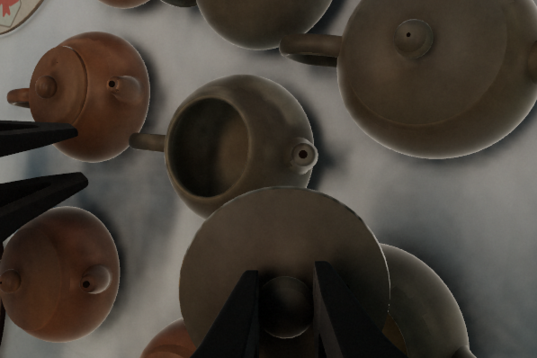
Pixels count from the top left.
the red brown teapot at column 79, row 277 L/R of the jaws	left
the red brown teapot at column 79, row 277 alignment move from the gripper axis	11.1 centimeters to the left, then 11.7 centimeters down
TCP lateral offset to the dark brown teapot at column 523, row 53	8.3 centimeters to the right
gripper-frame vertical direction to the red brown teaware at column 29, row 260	down
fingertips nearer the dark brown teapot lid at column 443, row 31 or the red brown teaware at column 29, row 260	the dark brown teapot lid
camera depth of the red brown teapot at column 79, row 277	27.9 centimeters
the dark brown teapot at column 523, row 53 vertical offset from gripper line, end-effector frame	2.8 centimeters up
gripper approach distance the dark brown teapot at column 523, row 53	8.2 centimeters
